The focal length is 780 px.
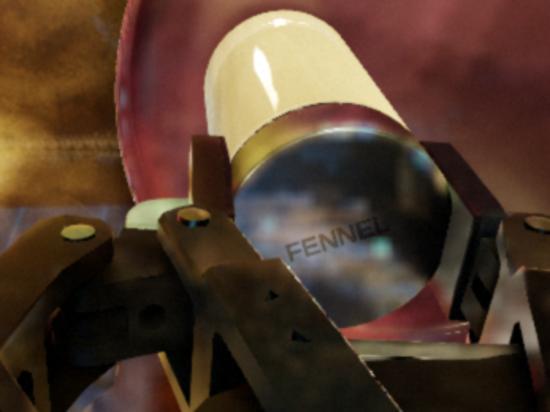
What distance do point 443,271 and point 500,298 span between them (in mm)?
30

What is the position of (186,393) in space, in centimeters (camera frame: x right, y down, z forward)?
(-1.4, 2.9, 11.9)

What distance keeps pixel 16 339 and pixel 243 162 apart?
2.52 inches

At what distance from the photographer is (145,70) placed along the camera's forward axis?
0.758 feet

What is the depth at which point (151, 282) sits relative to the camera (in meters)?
0.12

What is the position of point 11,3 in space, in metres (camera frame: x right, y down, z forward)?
(-0.076, -0.058, 0.221)

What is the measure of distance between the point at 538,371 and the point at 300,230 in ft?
0.20

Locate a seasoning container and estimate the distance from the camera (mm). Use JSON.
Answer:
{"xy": [263, 86], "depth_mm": 169}

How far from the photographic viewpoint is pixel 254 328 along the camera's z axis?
0.299 feet

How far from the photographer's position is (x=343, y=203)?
146 millimetres

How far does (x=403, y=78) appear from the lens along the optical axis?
9.55 inches

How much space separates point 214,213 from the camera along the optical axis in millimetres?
128

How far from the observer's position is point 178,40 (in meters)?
0.23

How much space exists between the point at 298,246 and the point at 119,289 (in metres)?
0.04

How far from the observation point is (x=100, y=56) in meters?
0.23
